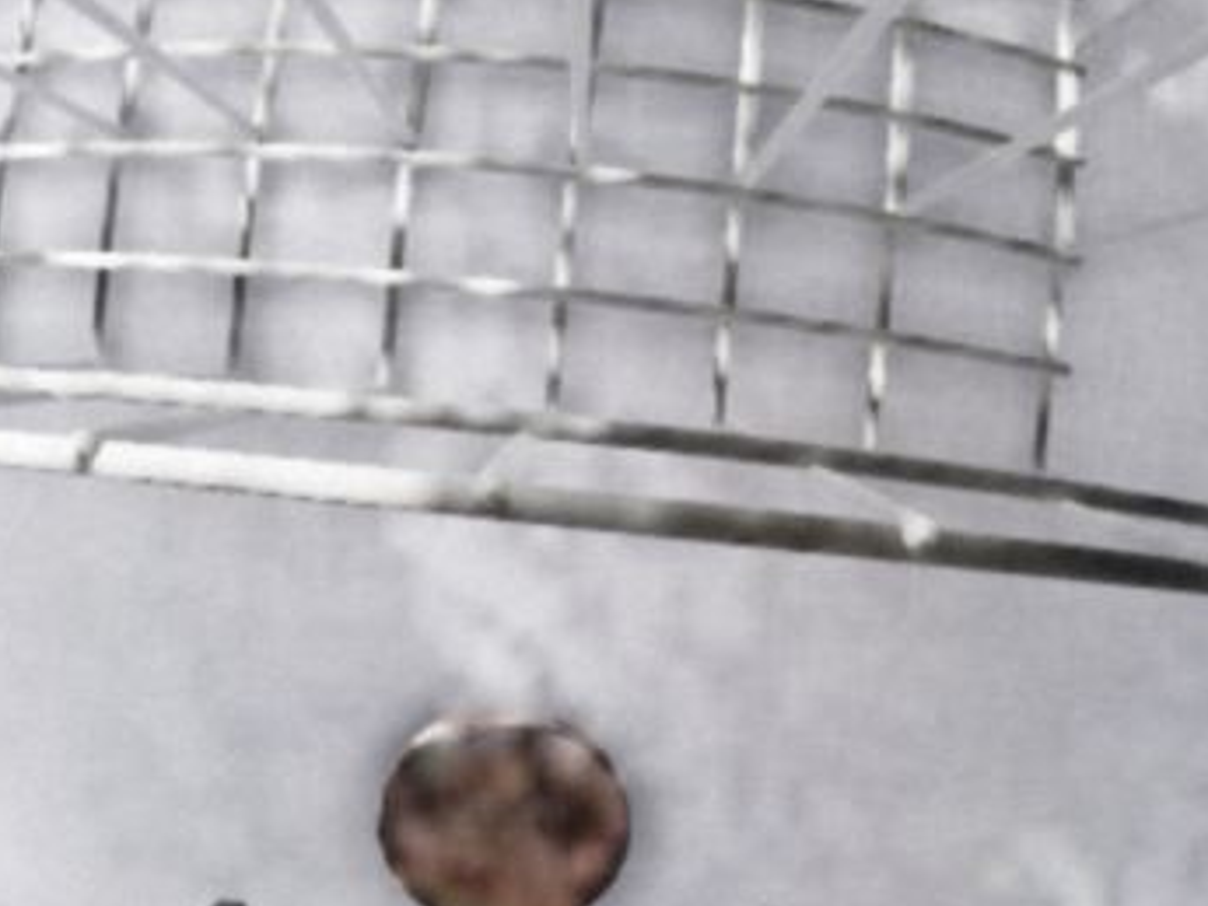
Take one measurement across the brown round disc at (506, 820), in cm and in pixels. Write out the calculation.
Physical size: about 4.6 cm
Endpoints: (379, 820), (630, 820)
Size in the image = 630 - 379 = 251 px
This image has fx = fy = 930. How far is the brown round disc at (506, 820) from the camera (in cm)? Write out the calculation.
Distance = focal length * physical size / size in the image = 930 * 4.6 / 251 = 17.0 cm
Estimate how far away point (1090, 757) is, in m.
0.169
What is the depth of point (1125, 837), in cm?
17.2
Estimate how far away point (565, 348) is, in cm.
15.7
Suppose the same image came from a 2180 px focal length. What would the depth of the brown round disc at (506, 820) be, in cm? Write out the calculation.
Distance = focal length * physical size / size in the image = 2180 * 4.6 / 251 = 40.0 cm
